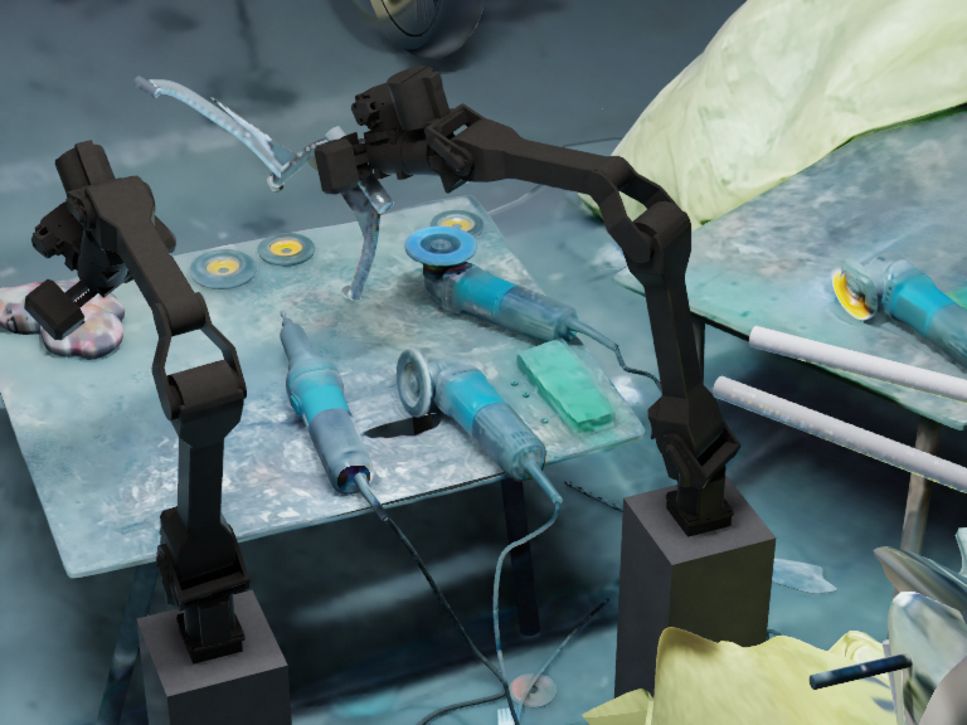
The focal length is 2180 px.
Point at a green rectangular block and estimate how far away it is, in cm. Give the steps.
Position in the image: (583, 408)
Edge pixels: (546, 405), (589, 370)
Apparent size = sqrt((589 - 546)**2 + (405 - 370)**2) = 55 px
Real size ~ 7.6 cm
Distance from the camera = focal length * real size / apparent size = 2180 * 7.6 / 55 = 301.2 cm
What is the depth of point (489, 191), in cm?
433.1
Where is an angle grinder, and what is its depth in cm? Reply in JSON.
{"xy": [936, 325], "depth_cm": 281.3}
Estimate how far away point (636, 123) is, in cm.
380.5
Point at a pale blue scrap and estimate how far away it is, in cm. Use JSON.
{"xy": [796, 573], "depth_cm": 311.6}
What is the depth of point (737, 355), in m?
3.556
